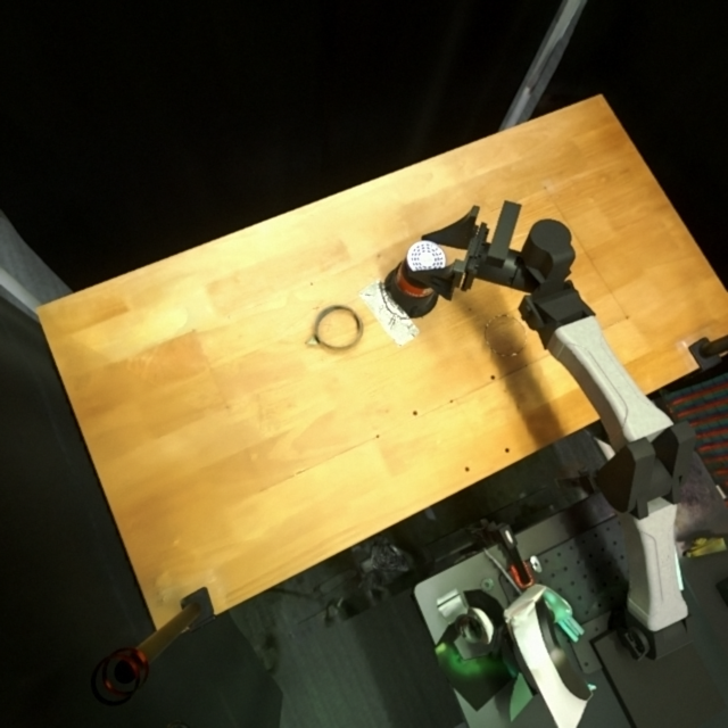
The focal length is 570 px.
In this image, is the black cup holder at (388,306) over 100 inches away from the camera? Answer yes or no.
no

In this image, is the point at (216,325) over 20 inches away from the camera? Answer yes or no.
yes

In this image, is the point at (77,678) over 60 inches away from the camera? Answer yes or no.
no

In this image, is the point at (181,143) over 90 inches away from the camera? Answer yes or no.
no

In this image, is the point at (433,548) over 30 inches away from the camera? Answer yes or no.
yes

